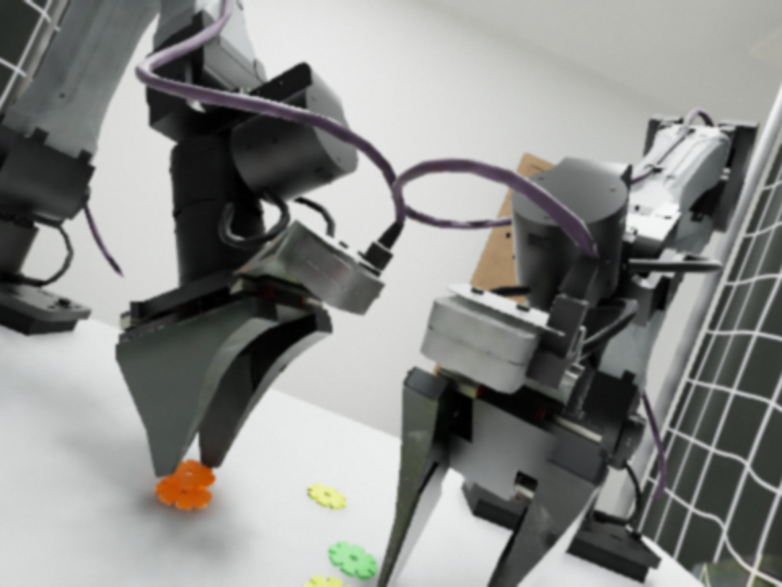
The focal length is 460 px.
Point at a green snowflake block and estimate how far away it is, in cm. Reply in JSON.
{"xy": [367, 563], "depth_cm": 28.0}
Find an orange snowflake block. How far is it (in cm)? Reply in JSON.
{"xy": [181, 501], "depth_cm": 26.4}
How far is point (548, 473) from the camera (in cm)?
19.3
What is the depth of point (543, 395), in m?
0.210
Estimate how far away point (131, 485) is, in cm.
26.4
